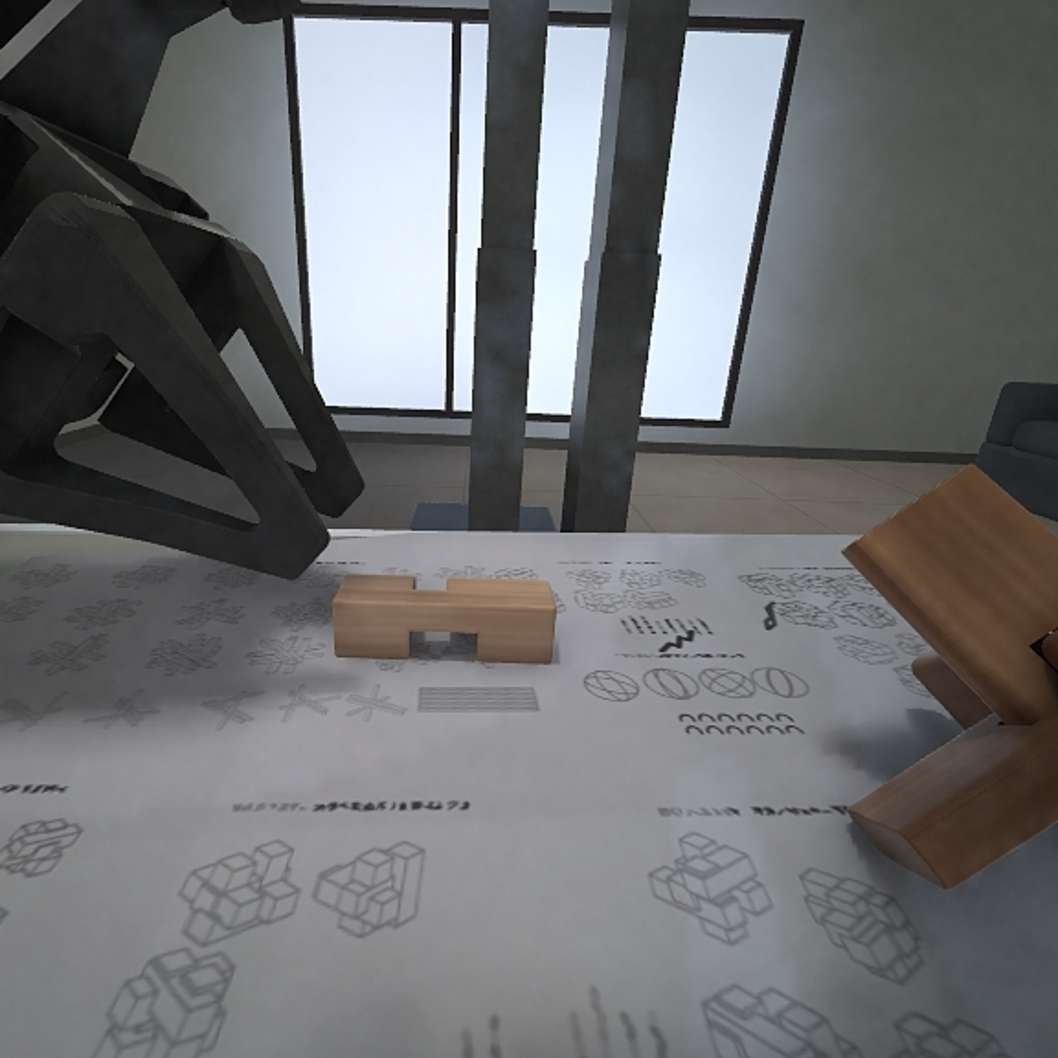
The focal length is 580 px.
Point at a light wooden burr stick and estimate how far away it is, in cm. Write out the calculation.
Position in the image: (375, 616)
Opposite edges: (332, 615), (554, 622)
Apparent size = √((554 - 332)² + (622 - 615)²) = 222 px
Actual size ≈ 6.1 cm
Depth = focal length × actual size / apparent size = 580 × 6.1 / 222 = 15.9 cm
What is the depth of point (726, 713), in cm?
14.8
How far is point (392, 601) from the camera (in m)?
0.16
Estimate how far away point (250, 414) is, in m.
0.12
